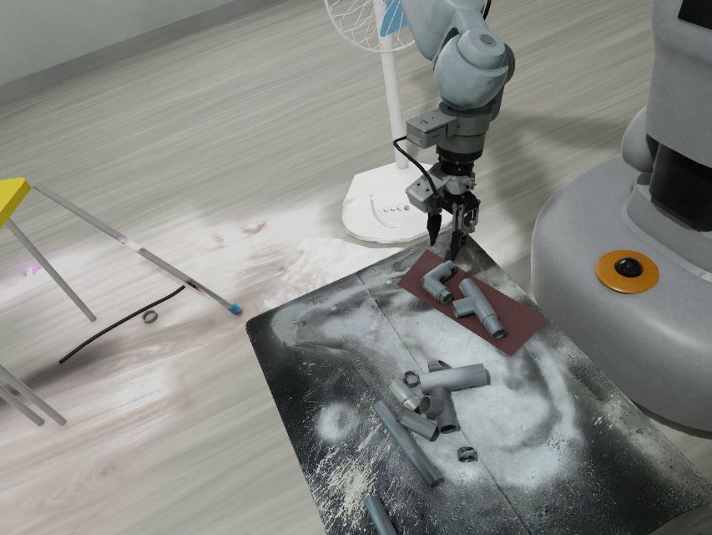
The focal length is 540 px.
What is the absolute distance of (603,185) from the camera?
3.505 ft

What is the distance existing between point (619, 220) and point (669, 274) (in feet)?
0.47

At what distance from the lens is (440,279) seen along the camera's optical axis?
95.6 centimetres

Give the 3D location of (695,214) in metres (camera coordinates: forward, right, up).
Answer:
(0.818, 0.507, 0.079)

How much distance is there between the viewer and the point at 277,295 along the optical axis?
4.496 feet

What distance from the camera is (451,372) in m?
0.81

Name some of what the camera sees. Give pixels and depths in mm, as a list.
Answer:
- long grey pipe (379, 512): 698 mm
- black cable (78, 348): 1360 mm
- grey pipe elbow fitting (435, 285): 936 mm
- wide grey pipe (464, 375): 806 mm
- grey pipe tee fitting (436, 403): 770 mm

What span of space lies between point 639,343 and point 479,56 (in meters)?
0.52

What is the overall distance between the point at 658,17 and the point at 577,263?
41.2 centimetres

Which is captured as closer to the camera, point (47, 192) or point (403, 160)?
point (47, 192)

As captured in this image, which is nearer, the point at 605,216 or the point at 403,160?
the point at 605,216

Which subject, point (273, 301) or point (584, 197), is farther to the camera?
point (273, 301)

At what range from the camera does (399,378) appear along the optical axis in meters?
0.83

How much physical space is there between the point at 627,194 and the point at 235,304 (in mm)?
902

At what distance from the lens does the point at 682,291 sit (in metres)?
0.87

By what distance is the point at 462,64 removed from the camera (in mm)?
690

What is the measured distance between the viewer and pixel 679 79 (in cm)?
70.4

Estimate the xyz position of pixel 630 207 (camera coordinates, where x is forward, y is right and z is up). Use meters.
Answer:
(0.976, 0.490, 0.107)
